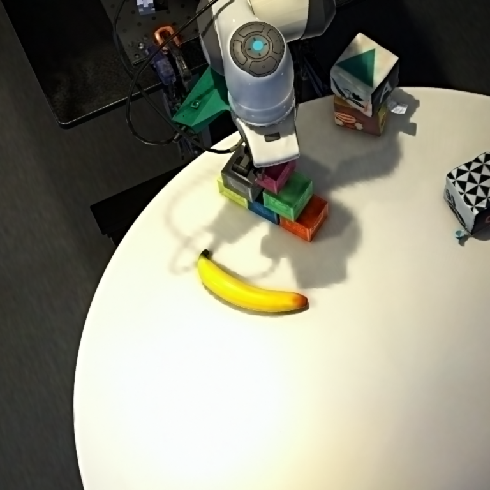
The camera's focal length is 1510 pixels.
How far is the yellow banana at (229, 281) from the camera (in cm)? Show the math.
Actual size ~ 15.7 cm
Edges: (197, 266), (290, 310)
Size in pixels = sqrt((290 - 197)**2 + (310 - 266)**2) = 103 px
Distance from the camera = focal length * actual size / size in pixels = 1510 * 15.7 / 103 = 230.2 cm
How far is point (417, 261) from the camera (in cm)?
230.6
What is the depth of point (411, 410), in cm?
222.1
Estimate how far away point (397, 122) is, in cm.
239.5
